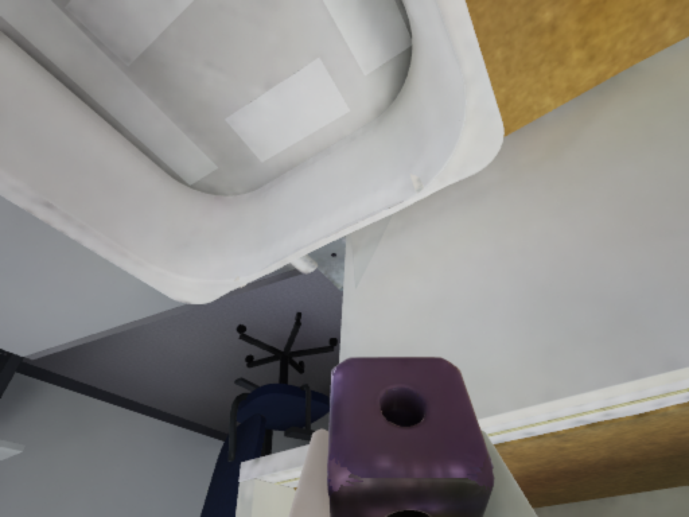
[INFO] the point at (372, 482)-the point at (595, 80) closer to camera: the point at (372, 482)
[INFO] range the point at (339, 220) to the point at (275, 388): 1818 mm
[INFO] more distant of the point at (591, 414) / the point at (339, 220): the point at (339, 220)
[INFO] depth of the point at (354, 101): 311 mm
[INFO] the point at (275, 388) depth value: 1934 mm
